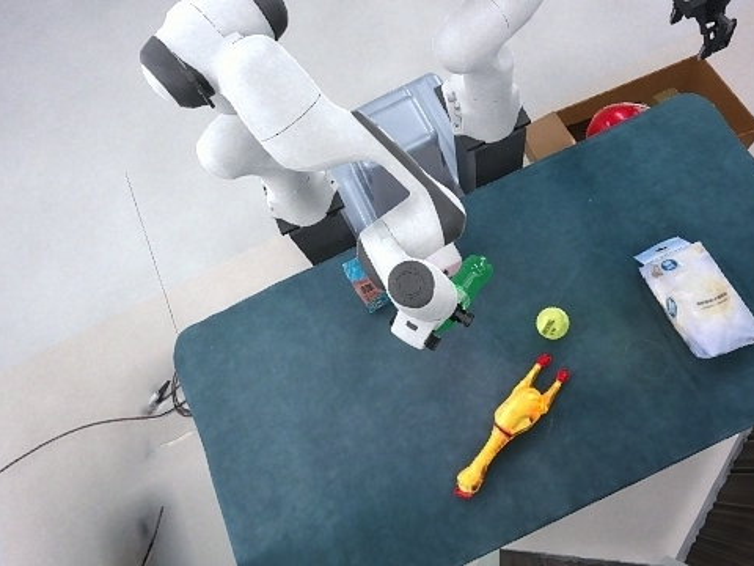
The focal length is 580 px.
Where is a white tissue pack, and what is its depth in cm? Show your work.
Position in the image: (695, 301)
Edges: (657, 243), (734, 348)
Apparent size = sqrt((734 - 657)^2 + (348 - 243)^2) = 130 px
Physical size ≈ 26.3 cm
Distance from the camera = focal length * physical size / apparent size = 580 * 26.3 / 130 = 117.3 cm
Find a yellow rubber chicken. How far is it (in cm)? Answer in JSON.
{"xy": [509, 425], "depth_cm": 116.1}
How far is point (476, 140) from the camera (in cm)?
142.7
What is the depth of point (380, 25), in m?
2.52
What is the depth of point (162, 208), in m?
2.39
